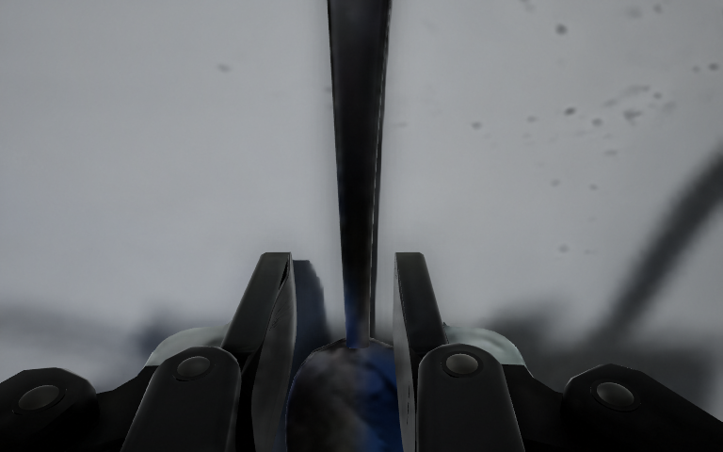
Camera-to-point (x=436, y=337) range? [millimetres] Format: JSON
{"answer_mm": 79}
Which of point (x=596, y=276) and point (x=286, y=268) is the camera farther from? Format: JSON
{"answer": "point (x=596, y=276)"}
Say how far point (x=252, y=226) is from point (x=286, y=268). [millimetres] Format: JSON
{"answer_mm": 23}
Not the pixel distance, the real one: how far is point (x=692, y=185) from point (x=436, y=337)? [millimetres] Format: JSON
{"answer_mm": 85}
Determine the distance from point (x=596, y=276) to point (x=625, y=111). [millimetres] Format: JSON
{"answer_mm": 42}
If I'm looking through this camera, how far away is point (x=367, y=265)? [millimetres] Format: JSON
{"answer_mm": 117}
What depth would a depth sensor at the camera report for point (x=252, y=226)? [millimetres] Format: JSON
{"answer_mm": 124}
How far away does point (x=692, y=185) sit from the point where this was shot? [millimetres] Format: JSON
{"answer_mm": 121}
